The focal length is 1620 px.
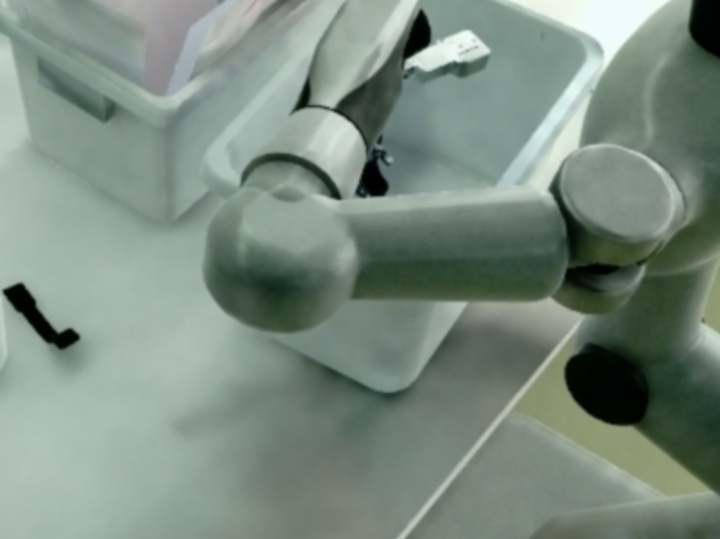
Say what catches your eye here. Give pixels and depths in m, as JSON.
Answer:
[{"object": "packet", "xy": [63, 16], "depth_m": 1.808}]

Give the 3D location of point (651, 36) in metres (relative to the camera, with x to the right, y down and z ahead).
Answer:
(0.270, -0.217, 1.511)

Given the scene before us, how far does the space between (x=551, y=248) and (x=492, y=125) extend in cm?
67.9

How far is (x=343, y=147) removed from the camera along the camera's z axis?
54.31 inches

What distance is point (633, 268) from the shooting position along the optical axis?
144.3 cm

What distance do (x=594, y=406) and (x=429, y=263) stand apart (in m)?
0.563

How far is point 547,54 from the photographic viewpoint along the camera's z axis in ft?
6.276

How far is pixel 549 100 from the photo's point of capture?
6.400 ft

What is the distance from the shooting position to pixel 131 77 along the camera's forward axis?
183.4 centimetres

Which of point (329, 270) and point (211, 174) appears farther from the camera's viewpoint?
point (211, 174)

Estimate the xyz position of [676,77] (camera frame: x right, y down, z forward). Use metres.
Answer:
(0.285, -0.173, 1.469)

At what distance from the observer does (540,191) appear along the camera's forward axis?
4.540 ft

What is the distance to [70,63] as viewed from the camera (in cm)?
182.4

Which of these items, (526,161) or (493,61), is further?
(493,61)

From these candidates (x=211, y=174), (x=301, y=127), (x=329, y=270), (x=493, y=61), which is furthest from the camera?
(x=493, y=61)

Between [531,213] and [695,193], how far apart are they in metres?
0.179

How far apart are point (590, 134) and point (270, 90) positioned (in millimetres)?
407

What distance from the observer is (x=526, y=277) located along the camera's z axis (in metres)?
1.362
